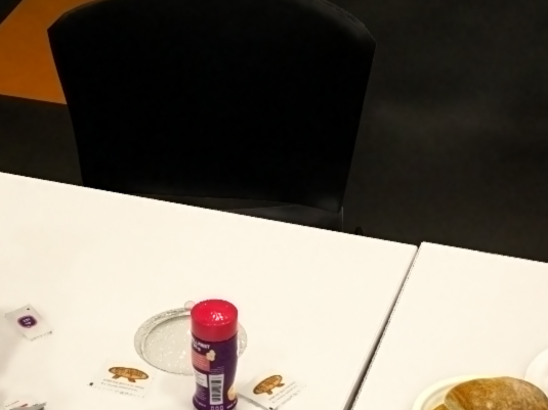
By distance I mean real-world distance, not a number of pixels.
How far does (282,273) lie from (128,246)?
0.632 feet

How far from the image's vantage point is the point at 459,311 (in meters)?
2.170

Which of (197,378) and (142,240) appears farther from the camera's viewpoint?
(142,240)

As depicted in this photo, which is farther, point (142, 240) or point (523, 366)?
point (142, 240)

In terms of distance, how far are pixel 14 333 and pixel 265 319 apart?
283 millimetres

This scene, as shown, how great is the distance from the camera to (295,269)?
2241 mm

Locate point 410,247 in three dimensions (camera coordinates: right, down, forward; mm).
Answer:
(164, 52, 2283)

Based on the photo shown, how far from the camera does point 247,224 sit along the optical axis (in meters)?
2.325

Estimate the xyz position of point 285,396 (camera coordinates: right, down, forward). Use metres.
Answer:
(0.012, 0.205, 2.027)

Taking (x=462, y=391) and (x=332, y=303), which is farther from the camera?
(x=332, y=303)

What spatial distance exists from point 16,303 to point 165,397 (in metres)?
0.250

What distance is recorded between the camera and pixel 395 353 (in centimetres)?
210.0

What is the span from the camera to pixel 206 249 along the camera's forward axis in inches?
89.57

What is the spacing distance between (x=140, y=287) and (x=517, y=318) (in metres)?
0.437

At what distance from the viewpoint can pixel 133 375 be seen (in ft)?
6.738

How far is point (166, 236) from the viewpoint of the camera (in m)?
2.300

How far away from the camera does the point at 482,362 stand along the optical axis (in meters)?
2.086
